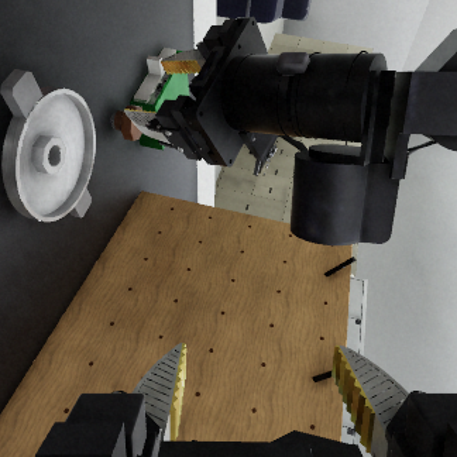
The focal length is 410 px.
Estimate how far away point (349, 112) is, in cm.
25.0
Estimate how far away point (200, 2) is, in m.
0.782
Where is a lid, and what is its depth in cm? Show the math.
Position in the image: (33, 167)
Opposite edges: (47, 86), (49, 221)
Apparent size = √((49 − 47)² + (221 − 86)²) = 135 px
Actual size ≈ 11.6 cm
Depth = focal length × actual size ÷ apparent size = 410 × 11.6 ÷ 135 = 35.2 cm
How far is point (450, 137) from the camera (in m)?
0.243
